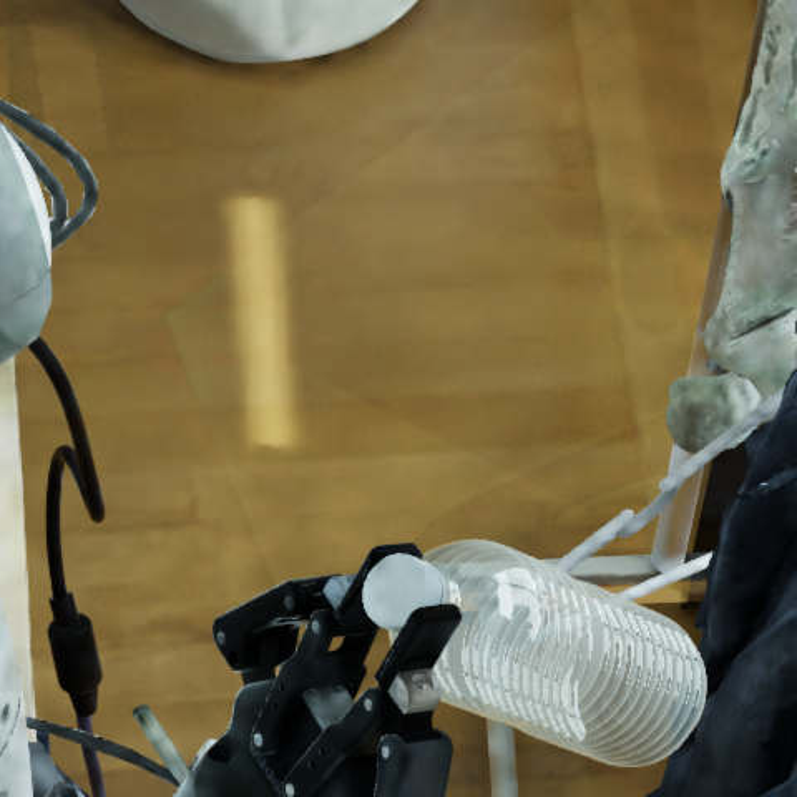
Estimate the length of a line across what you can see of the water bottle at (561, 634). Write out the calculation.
Actual size ≈ 6.4 cm
Edge pixels: (524, 732), (582, 581)
Size in the image = √((582 − 524)² + (732 − 581)²) = 162 px
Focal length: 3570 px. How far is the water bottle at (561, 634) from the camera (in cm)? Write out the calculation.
Depth = focal length × actual size / size in the image = 3570 × 6.4 / 162 = 141.0 cm
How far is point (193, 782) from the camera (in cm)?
139.0
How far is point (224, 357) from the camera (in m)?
2.816
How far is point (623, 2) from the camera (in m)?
3.033
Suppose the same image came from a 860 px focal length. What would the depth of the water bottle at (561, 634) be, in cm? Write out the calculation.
Depth = focal length × actual size / size in the image = 860 × 6.4 / 162 = 34.0 cm
